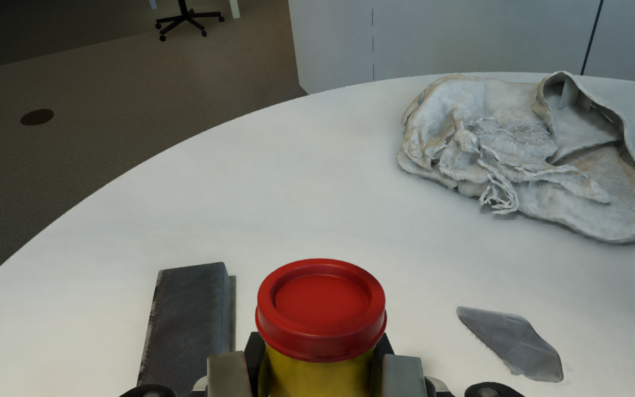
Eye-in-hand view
vertical error from the gripper's centerline to the grey cloth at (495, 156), wrist view = 7.4 centimeters up
L/R of the grey cloth w.r.t. gripper = Right
remaining end effector advance to the grey cloth = 21.9 centimeters
